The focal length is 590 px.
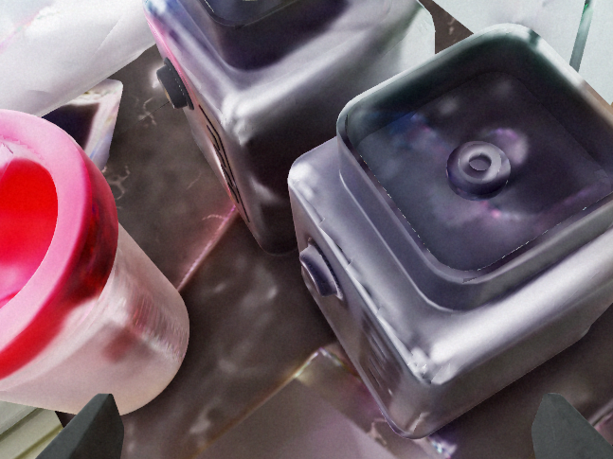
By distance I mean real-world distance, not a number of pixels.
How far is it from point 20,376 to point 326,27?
0.922 ft

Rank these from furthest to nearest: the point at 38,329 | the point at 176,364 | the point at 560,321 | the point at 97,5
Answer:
the point at 176,364 > the point at 97,5 > the point at 560,321 > the point at 38,329

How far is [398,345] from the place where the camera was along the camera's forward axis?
319mm

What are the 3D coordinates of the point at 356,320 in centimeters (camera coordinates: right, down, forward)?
(3.3, 5.9, 38.3)

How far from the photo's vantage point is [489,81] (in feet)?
1.163

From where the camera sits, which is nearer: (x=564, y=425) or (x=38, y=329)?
(x=564, y=425)

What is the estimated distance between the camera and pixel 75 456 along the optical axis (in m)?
0.105

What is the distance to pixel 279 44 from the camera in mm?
375

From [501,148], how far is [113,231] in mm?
232

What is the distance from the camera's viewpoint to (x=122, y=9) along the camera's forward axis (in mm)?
489

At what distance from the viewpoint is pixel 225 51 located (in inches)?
14.77

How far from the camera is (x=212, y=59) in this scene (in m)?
0.411

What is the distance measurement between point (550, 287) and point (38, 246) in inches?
11.28

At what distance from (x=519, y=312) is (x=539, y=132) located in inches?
4.15

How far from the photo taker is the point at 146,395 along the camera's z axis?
19.59 inches

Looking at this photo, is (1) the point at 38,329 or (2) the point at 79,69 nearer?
(1) the point at 38,329

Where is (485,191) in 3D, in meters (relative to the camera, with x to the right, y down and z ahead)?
(0.097, -0.020, 0.316)
